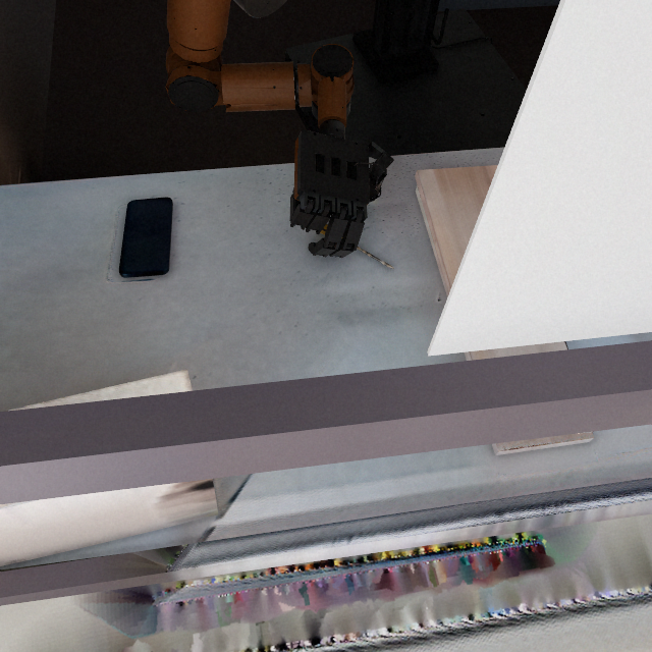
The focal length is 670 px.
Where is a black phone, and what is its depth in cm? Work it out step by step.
Location: (140, 221)
Edges: (123, 236), (171, 238)
Span in pixels = sqrt((171 - 123)**2 + (238 - 236)**2) = 48 px
Physical span ~ 8.7 cm
Depth = focal length * physical span / span in pixels = 670 * 8.7 / 48 = 121.4 cm
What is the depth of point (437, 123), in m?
1.654
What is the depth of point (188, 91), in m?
1.250
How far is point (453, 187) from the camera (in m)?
1.263
